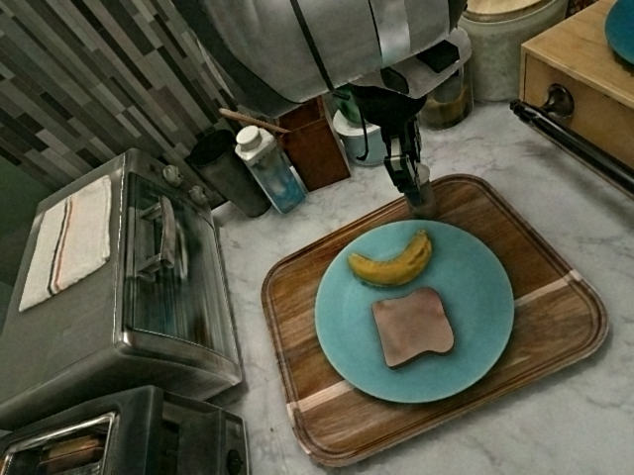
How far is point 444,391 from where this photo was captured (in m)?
0.406

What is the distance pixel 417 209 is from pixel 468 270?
113mm

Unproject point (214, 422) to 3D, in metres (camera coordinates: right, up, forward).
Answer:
(-0.101, -0.183, 0.365)

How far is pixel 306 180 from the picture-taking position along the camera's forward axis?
0.690m

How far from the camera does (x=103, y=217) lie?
51.7 cm

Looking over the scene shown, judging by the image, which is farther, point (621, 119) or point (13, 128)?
point (13, 128)

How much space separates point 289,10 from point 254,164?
40.0cm

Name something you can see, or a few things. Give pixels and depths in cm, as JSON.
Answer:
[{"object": "white striped towel", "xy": [56, 268], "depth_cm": 48.7}, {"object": "blue bottle", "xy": [272, 177], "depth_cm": 63.8}, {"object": "yellow banana", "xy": [409, 259], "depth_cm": 50.2}, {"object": "black cup", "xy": [222, 162], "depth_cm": 61.5}, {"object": "toast", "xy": [424, 333], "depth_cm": 45.0}]

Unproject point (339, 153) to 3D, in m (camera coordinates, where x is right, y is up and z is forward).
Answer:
(0.039, 0.147, 0.647)

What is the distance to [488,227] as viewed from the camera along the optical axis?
20.40 inches

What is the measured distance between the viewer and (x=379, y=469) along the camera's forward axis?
1.380 feet

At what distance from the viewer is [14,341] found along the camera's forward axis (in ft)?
1.465

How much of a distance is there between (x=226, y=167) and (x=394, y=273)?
33.2 centimetres

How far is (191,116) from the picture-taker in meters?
0.654

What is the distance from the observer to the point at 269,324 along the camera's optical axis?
21.89 inches

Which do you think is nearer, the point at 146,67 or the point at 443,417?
the point at 443,417

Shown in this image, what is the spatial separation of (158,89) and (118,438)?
1.670ft
